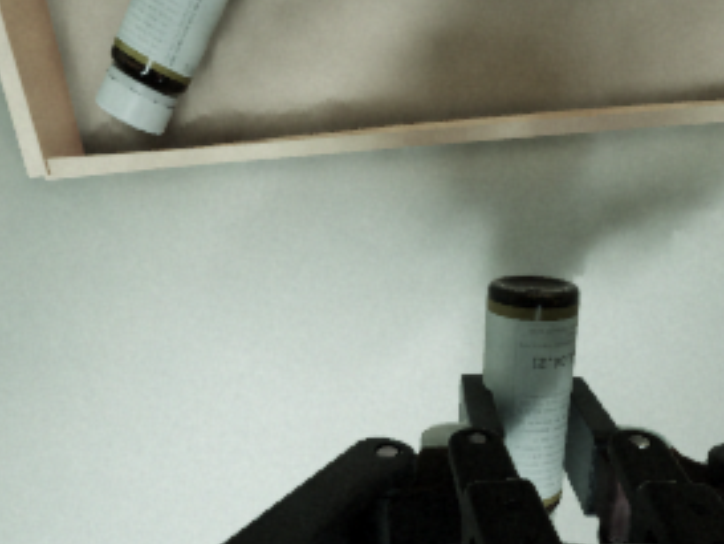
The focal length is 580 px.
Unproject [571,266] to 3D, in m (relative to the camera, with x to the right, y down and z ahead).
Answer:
(0.082, -0.001, 0.217)

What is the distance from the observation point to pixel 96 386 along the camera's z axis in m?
0.247

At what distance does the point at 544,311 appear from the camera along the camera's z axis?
13.6cm

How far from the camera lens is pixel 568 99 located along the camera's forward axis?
0.666 feet

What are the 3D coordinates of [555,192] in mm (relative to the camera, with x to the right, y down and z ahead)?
(73, -29, 212)

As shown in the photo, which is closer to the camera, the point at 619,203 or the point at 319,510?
the point at 319,510

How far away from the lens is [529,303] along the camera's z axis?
13.7 centimetres

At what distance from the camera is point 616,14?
19.6 cm

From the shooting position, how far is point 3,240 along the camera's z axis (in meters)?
0.237

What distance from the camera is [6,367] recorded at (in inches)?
9.81

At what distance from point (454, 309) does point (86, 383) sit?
15.3 cm

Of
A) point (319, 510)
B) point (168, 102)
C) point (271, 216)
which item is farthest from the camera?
point (271, 216)

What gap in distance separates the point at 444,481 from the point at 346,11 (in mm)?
160

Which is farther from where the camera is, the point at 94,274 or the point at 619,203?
the point at 94,274

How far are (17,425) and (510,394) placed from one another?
215 millimetres

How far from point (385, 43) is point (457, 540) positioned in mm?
161

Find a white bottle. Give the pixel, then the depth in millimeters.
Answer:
(171, 22), 188 millimeters

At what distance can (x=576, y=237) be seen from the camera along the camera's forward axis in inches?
8.45
